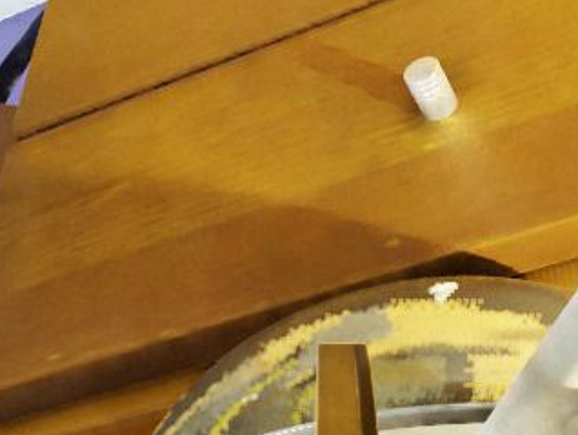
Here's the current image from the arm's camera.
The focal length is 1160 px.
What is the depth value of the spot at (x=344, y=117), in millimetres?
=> Maybe 372 mm.
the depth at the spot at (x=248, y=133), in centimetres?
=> The camera is 39.0 cm from the spot at (x=248, y=133).
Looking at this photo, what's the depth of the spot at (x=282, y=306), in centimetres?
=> It's roughly 33.1 cm from the lens.
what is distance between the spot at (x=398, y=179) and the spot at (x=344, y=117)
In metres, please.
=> The distance is about 0.039 m.
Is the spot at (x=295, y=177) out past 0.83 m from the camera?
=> no
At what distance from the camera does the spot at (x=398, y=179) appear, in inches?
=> Estimated at 13.5 in.
